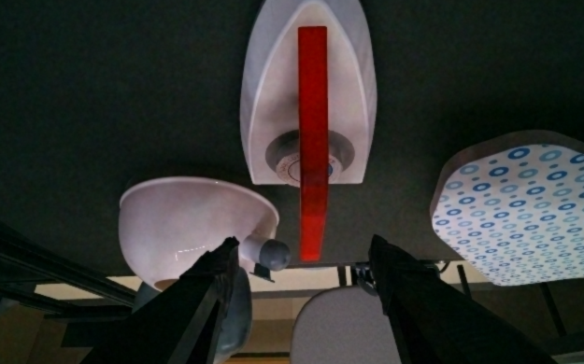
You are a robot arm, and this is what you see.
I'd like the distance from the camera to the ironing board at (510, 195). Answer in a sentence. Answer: The depth of the ironing board at (510, 195) is 0.196 metres.
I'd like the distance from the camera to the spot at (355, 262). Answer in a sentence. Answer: The depth of the spot at (355, 262) is 0.414 metres.
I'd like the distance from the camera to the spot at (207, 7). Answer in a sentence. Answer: The depth of the spot at (207, 7) is 0.135 metres.
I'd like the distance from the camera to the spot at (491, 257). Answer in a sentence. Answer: The depth of the spot at (491, 257) is 0.288 metres.
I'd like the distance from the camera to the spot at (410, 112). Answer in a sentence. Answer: The depth of the spot at (410, 112) is 0.188 metres.
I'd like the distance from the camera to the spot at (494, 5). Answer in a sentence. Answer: The depth of the spot at (494, 5) is 0.135 metres.
